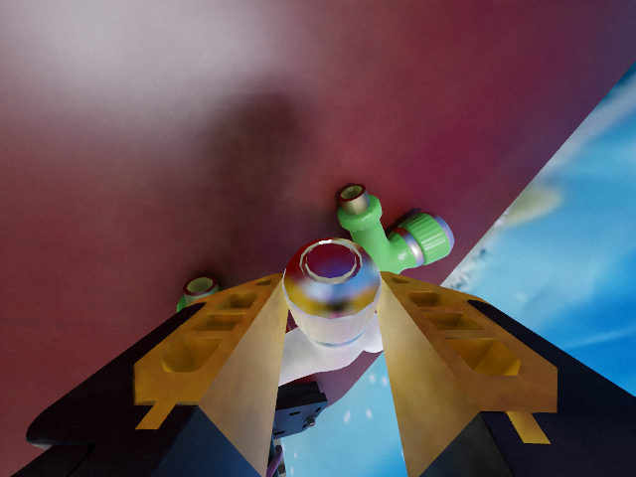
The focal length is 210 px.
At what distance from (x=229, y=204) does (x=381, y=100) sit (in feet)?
0.356

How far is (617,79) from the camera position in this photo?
196mm

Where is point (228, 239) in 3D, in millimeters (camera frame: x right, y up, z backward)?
(-57, -1, -133)

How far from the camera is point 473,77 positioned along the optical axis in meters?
0.140

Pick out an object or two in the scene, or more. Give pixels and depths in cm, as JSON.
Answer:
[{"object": "white faucet", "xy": [322, 286], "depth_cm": 7.0}, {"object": "green faucet", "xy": [359, 208], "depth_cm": 12.9}]

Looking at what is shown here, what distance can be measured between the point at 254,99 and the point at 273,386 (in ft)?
0.405

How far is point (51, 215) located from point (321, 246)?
12.4cm

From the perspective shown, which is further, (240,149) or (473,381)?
(240,149)

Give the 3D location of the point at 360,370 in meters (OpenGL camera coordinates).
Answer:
(0.062, -0.194, -0.311)

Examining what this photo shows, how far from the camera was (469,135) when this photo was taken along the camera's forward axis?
16.4 centimetres

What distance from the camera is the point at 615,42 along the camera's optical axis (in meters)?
0.172

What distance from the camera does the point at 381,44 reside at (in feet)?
0.362

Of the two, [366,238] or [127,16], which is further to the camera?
[366,238]

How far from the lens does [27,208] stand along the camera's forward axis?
0.092m

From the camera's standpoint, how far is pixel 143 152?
97 mm

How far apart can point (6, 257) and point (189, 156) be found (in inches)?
3.73

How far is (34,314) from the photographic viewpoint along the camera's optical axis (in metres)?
0.114

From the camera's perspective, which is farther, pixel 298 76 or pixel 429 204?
pixel 429 204
